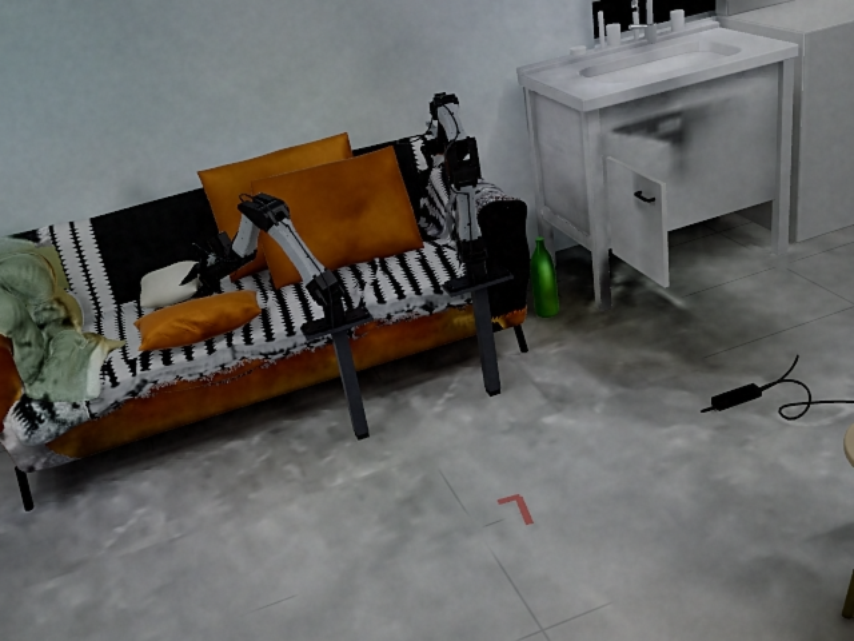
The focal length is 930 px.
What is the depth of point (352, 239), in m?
3.10
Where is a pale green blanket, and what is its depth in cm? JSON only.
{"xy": [35, 291], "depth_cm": 285.9}
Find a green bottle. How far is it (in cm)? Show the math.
Position in the image: (541, 290)
Edge pixels: (539, 237), (547, 317)
Size in pixels = √((547 − 539)² + (317 − 237)²) = 80 px
Actual size ≈ 31.1 cm
Depth = focal length × actual size / size in pixels = 930 × 31.1 / 80 = 361.5 cm
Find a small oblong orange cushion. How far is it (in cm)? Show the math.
Position in the image: (184, 322)
Edge pixels: (140, 335), (258, 305)
Size in pixels = √((258 − 140)² + (335 − 305)²) = 122 px
Actual size ≈ 36.1 cm
Depth = focal length × actual size / size in pixels = 930 × 36.1 / 122 = 275.2 cm
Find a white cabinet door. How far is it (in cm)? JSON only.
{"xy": [637, 215], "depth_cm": 309.5}
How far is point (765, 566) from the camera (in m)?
2.23
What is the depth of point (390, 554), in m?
2.47
